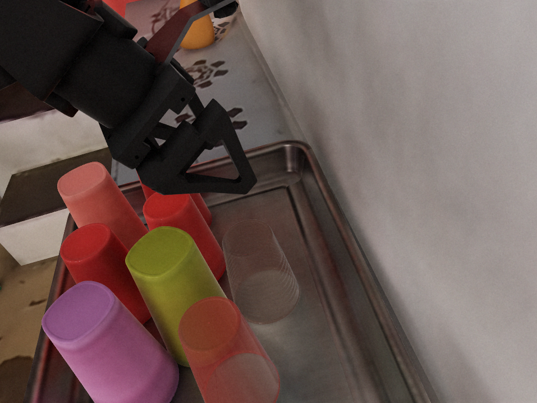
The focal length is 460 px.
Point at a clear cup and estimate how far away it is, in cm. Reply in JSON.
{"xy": [267, 265], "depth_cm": 42.8}
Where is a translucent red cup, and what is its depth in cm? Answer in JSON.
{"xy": [235, 367], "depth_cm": 35.1}
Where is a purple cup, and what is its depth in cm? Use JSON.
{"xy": [102, 322], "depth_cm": 35.1}
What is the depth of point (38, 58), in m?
0.24
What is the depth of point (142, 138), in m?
0.27
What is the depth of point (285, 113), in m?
0.77
